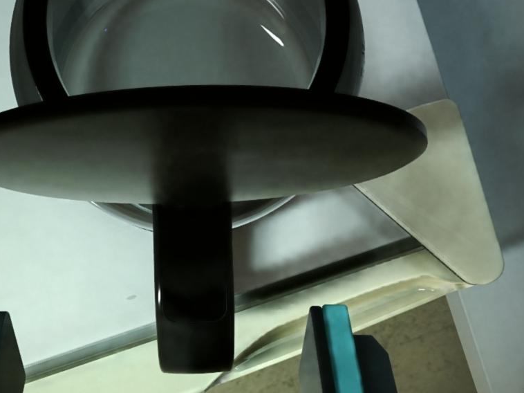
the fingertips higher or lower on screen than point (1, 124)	lower
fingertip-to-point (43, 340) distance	27.7 cm
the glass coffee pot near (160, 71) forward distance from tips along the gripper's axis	27.3 cm
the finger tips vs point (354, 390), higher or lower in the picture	higher
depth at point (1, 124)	13.4 cm
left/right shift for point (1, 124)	left: 3.0 cm
